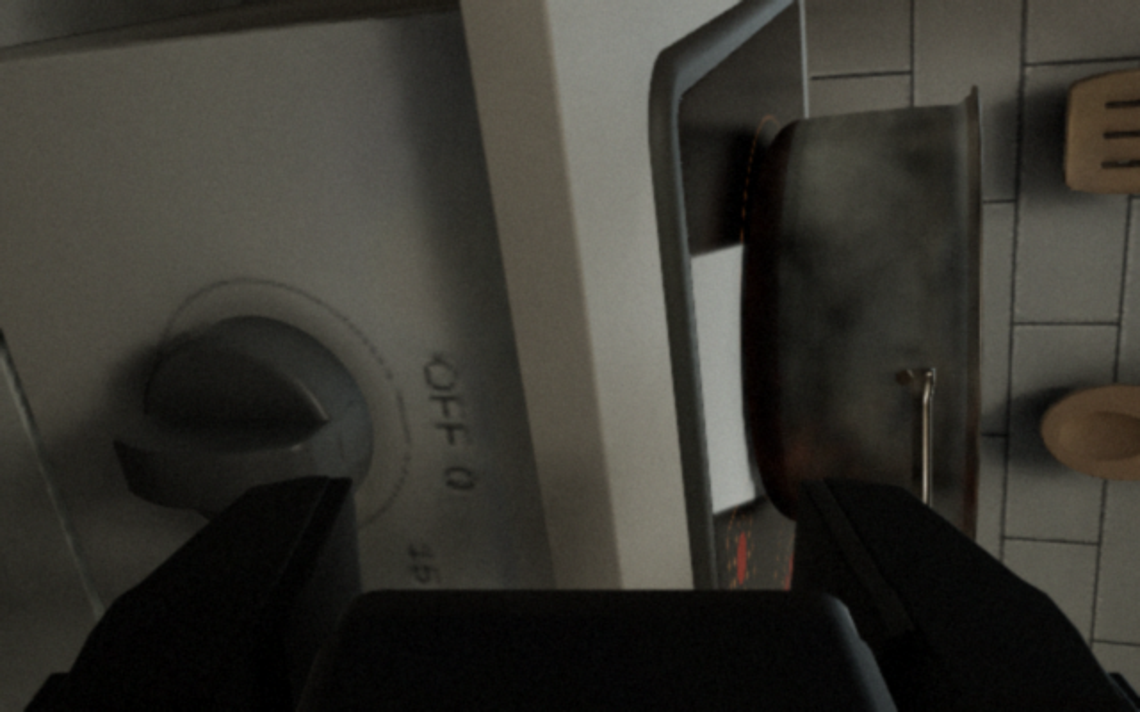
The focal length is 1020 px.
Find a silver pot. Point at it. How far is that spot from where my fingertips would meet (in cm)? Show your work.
Where the fingertips would meet: pixel (577, 553), depth: about 12.4 cm
Silver pot: pixel (895, 289), depth: about 22.4 cm
Ahead = object depth - fingertip depth = 22.4 - 12.4 = 10.0 cm
Right of the fingertips: about 7.0 cm
Down from the fingertips: about -3.9 cm
Total distance = sqrt(ahead^2 + right^2 + down^2) = sqrt(10.0^2 + 7.0^2 + (-3.9)^2) = 12.8 cm
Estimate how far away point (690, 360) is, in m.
0.196
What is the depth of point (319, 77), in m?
0.158
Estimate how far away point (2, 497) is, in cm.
22.4
